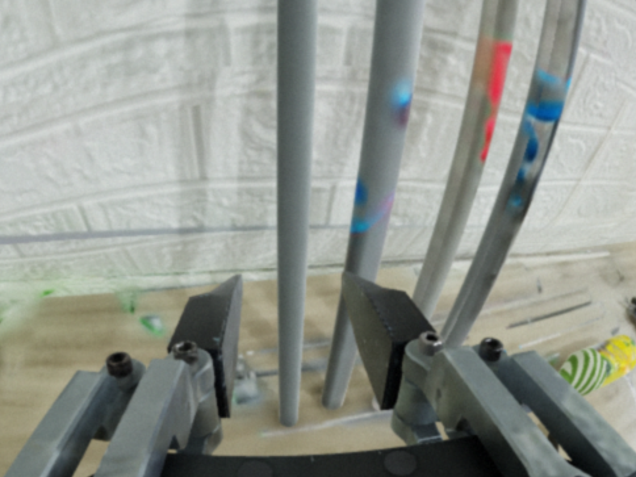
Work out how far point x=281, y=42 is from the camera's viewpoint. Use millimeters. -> Approximately 137 millimeters.
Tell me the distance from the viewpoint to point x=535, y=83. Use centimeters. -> Approximately 17.1 centimeters.
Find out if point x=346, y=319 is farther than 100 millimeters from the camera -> Yes.
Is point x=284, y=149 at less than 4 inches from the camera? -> No.
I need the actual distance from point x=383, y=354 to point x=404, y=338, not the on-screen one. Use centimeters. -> Approximately 0.8 centimeters.
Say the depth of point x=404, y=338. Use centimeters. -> Approximately 7.9 centimeters.
